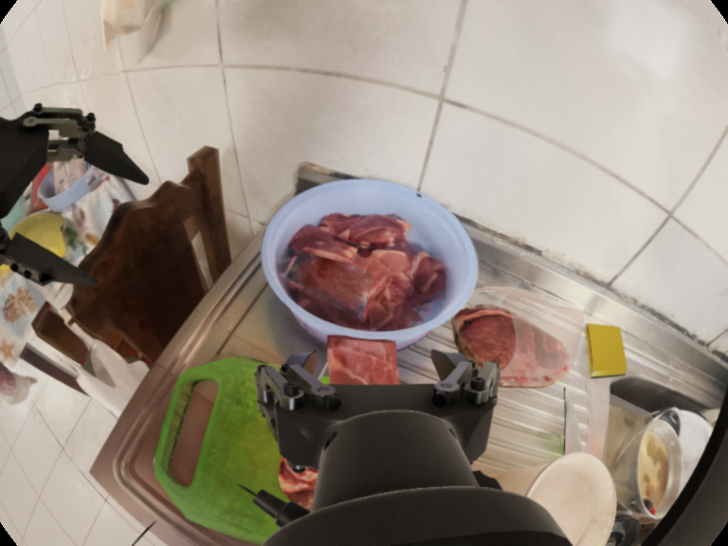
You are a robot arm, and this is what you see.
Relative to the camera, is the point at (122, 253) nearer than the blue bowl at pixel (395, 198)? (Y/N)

Y

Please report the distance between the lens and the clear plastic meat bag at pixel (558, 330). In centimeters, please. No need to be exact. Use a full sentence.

The clear plastic meat bag at pixel (558, 330) appears at a camera distance of 33 cm.

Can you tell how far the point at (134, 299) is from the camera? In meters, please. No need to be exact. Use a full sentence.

From where the picture was taken, the point at (134, 299) is about 0.35 m away.

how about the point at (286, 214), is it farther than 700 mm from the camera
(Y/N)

N

